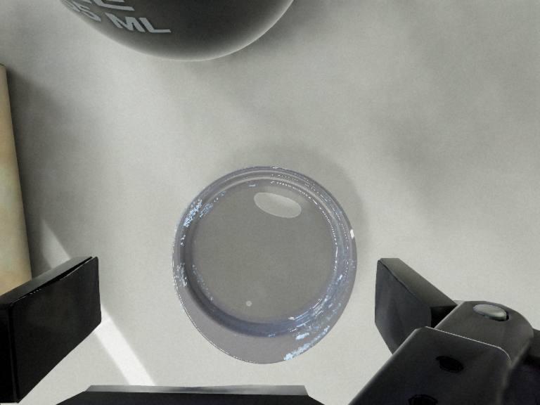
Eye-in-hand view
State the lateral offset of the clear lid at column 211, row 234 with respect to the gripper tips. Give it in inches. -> 0.6 left
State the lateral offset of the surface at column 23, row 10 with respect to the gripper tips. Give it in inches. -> 3.7 left
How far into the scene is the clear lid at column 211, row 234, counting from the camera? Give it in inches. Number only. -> 6.0
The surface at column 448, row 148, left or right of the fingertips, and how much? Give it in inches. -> 3.5 right
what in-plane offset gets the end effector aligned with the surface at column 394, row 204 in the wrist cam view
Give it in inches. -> 2.6 right, then 0.8 up
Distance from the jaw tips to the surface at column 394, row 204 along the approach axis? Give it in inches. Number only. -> 1.5
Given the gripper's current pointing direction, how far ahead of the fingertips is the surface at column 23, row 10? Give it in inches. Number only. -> 1.6
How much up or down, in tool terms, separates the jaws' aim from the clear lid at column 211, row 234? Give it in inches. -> 0.3 up
